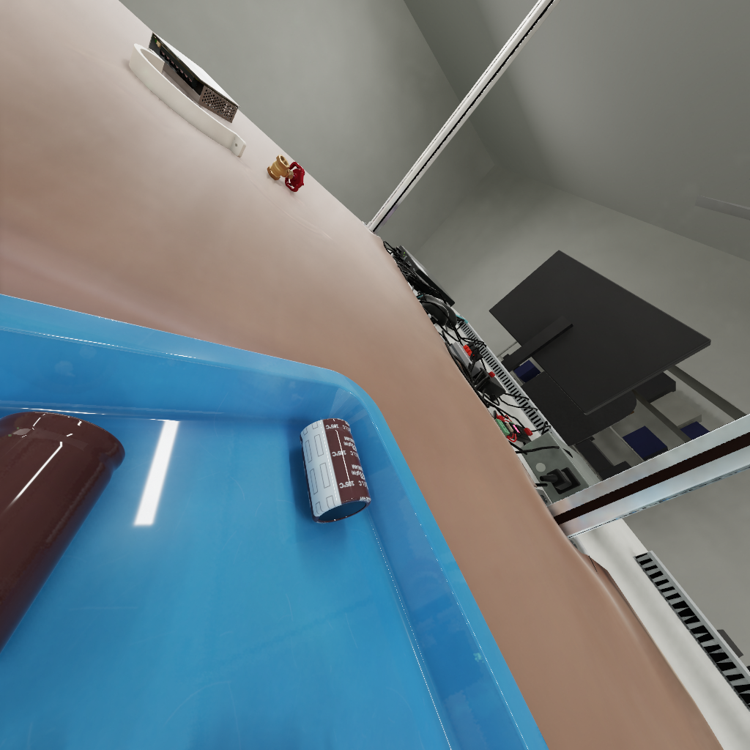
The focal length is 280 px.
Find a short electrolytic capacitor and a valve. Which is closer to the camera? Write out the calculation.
Short electrolytic capacitor: pixel (339, 501), depth: about 12.3 cm
Valve: pixel (277, 168), depth: about 55.0 cm
Compare the depths: 12.3 < 55.0
Answer: short electrolytic capacitor
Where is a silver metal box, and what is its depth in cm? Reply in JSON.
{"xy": [216, 102], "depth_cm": 56.8}
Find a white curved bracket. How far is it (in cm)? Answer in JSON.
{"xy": [142, 59], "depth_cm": 38.9}
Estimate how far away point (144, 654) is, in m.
0.08
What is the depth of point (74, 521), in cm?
6.9
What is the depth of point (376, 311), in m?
0.46
